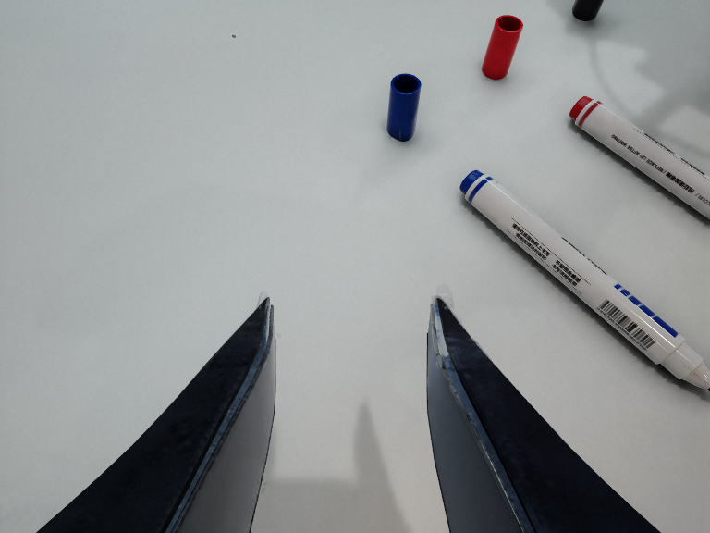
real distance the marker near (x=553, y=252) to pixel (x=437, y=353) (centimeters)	15
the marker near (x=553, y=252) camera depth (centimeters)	22
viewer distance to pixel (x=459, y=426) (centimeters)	8
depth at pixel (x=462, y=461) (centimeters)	8
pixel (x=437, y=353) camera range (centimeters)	9
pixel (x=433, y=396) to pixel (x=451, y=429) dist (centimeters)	1
